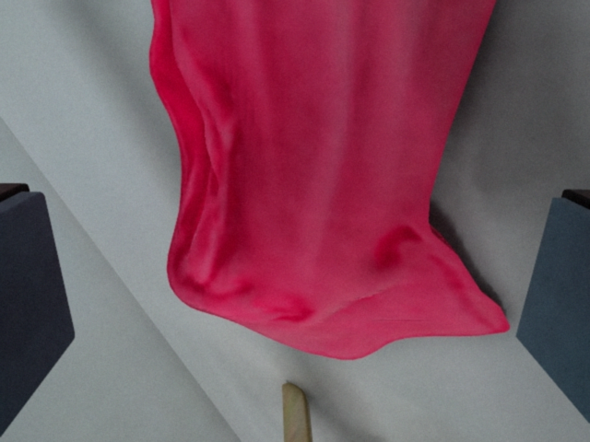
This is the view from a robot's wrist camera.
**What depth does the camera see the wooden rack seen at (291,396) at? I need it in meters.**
0.312

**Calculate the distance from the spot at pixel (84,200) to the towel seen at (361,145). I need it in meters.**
0.404

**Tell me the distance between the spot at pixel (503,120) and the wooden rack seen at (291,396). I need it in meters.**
0.270

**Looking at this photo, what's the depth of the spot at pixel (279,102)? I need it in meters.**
0.119

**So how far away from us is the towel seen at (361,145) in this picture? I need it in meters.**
0.108

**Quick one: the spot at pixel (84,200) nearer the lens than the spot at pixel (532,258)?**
no

